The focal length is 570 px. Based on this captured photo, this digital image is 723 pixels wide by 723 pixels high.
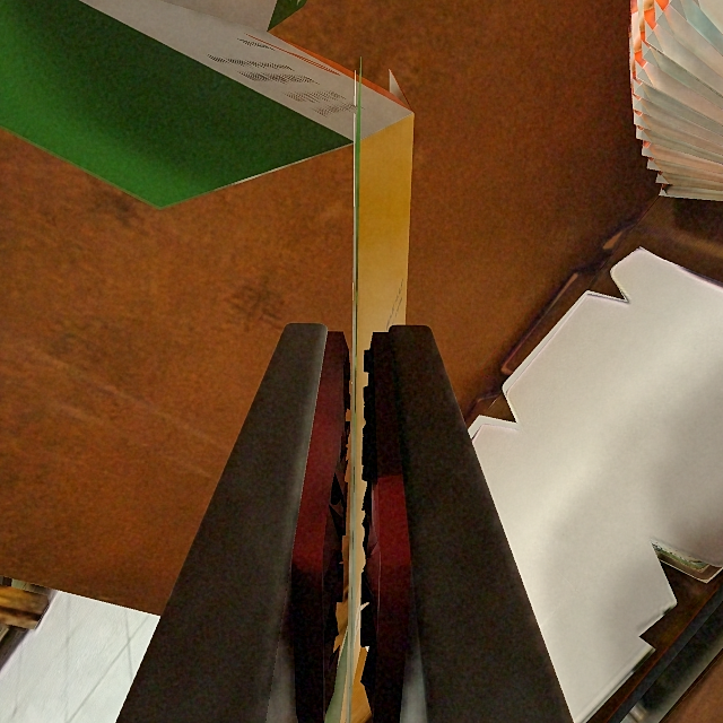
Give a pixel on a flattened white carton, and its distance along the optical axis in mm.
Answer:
(545, 340), 409 mm

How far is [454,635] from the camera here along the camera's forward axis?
3.0 centimetres

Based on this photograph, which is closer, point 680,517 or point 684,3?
point 684,3

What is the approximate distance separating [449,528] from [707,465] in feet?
1.015

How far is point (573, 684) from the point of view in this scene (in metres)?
0.287

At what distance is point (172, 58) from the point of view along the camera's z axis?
6.7 cm

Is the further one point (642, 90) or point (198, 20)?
point (642, 90)

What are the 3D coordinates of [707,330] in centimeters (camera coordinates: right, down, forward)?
(19.9, -1.8, 32.5)

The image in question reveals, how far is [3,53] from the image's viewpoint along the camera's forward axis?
51mm

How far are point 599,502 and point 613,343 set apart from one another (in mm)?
104

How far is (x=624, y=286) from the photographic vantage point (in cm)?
38.0

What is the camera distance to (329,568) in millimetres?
38

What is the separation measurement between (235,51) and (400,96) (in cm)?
9.2

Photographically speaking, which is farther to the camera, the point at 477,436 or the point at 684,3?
the point at 477,436

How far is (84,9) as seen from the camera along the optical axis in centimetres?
6.5

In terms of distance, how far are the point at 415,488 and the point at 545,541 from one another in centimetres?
32.6

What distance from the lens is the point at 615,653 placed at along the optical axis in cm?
28.0

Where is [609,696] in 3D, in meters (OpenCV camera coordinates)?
(0.120, 0.161, 0.273)
